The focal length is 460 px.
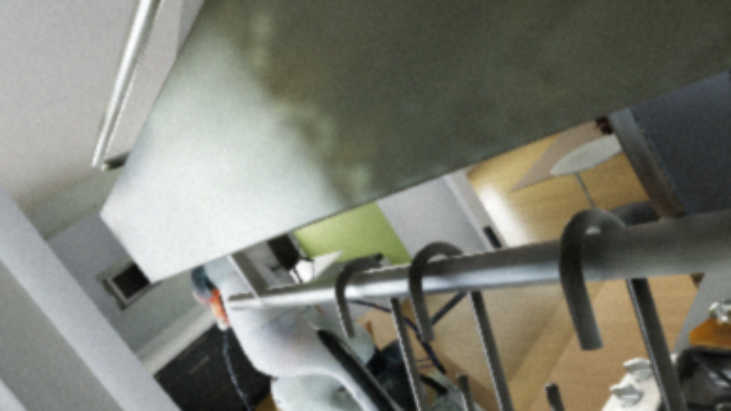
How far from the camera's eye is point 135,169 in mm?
163

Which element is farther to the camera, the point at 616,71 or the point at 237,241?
the point at 237,241

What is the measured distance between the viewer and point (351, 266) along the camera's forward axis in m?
0.14

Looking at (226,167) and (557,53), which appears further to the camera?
(226,167)

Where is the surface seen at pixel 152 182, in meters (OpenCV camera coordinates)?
(-0.079, -0.008, 0.159)

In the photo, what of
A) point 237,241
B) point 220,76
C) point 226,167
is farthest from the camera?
point 237,241

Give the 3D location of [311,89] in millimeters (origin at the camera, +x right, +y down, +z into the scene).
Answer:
(-10, -20, 82)

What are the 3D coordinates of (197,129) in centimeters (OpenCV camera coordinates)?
(-4.4, -2.0, 11.6)

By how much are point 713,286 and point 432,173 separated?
133.8 centimetres

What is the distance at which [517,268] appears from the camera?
3.86 inches

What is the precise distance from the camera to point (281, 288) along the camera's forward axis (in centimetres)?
18.6

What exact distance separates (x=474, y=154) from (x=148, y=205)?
149 mm

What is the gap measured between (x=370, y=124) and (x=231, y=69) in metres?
0.04

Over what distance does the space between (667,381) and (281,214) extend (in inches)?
3.41

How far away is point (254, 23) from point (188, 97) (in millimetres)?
38

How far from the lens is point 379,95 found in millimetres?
74

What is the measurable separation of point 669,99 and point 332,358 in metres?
1.24

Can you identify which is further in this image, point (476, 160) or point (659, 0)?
point (476, 160)

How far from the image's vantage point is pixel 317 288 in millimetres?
161

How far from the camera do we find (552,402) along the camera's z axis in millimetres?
137

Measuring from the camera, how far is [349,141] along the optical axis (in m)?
0.08

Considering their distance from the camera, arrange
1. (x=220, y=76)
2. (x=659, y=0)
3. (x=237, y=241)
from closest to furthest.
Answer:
(x=659, y=0) → (x=220, y=76) → (x=237, y=241)

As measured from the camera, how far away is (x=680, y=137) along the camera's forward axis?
1.44 meters
